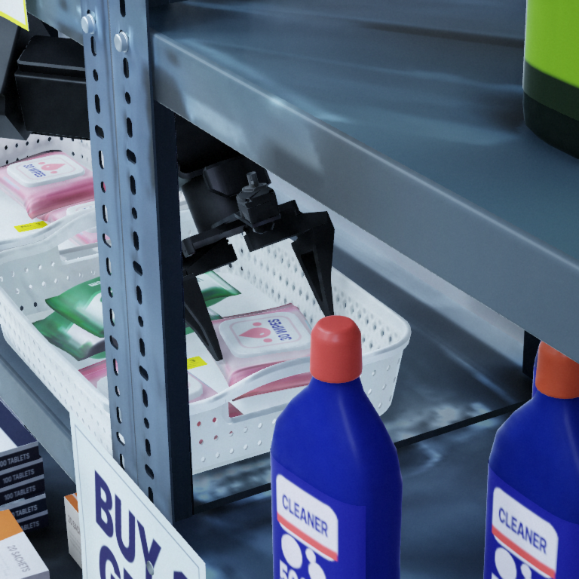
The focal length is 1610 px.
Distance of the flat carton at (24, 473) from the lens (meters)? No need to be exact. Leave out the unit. 1.8
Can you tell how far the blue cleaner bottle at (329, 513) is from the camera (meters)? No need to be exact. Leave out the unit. 1.0
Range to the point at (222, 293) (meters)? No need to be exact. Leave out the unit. 1.4
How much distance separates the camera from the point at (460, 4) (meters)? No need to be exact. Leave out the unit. 1.0
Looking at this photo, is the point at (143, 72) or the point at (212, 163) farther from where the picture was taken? point at (212, 163)
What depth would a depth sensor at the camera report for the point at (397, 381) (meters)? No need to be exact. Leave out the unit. 1.3
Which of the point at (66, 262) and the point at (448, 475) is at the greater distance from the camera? point at (66, 262)
